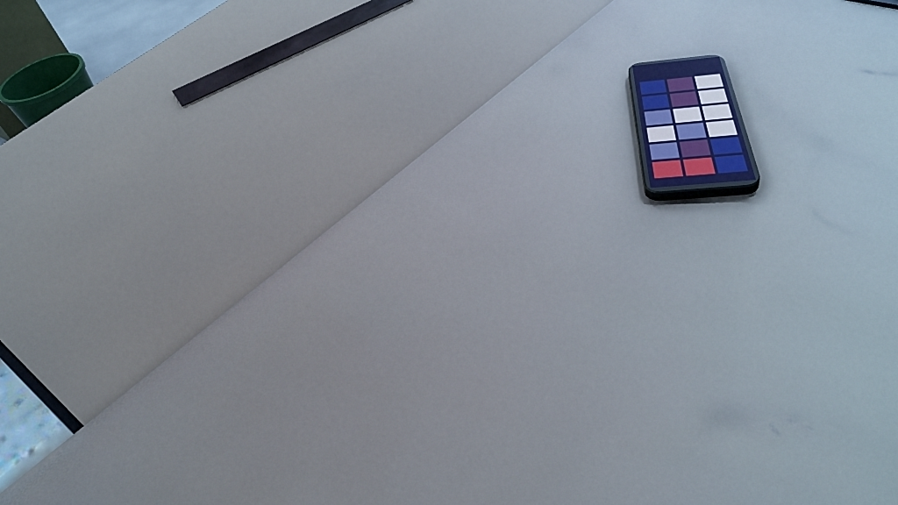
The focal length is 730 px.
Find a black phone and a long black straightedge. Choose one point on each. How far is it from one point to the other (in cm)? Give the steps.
Black phone: at (704, 161), depth ≈ 51.0 cm
Long black straightedge: at (224, 79), depth ≈ 73.8 cm
Gap in the image plane ≈ 41.7 cm
Depth gap = 73.8 - 51.0 = 22.8 cm
Total distance = √(gap in the image plane² + depth gap²) = √(41.7² + 22.8²) = 47.5 cm
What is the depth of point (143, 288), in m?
0.55
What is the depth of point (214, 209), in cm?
59.9
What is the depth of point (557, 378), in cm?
42.2
